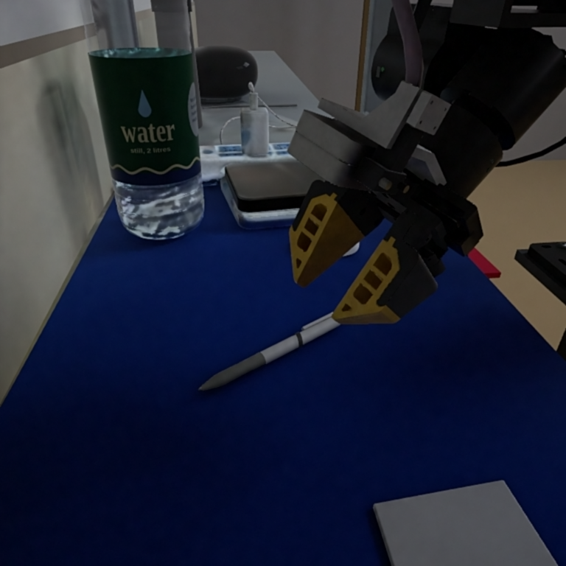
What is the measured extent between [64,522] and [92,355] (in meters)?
0.139

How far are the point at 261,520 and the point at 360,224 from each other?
0.646 ft

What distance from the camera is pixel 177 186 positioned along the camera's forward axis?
495 millimetres

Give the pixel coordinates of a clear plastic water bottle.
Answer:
(143,46)

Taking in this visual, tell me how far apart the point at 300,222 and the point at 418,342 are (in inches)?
5.91

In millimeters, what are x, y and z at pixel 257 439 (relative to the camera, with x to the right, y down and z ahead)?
(-16, 100, 293)

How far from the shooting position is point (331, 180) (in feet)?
0.733

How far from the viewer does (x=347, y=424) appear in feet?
0.999

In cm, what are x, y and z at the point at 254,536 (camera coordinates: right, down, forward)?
(-1.5, 13.3, 24.1)

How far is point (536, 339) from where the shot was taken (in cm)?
38.2

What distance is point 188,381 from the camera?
33.7 centimetres

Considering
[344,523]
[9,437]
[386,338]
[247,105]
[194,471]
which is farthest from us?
[247,105]

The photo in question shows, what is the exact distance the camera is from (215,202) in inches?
24.88

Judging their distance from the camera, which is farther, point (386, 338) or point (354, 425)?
point (386, 338)

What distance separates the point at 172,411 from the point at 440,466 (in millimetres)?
175

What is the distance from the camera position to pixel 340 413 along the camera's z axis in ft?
1.023

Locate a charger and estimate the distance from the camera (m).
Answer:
[259,127], 0.656 m

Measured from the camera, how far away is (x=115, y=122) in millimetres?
452

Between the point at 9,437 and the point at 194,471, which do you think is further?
the point at 9,437
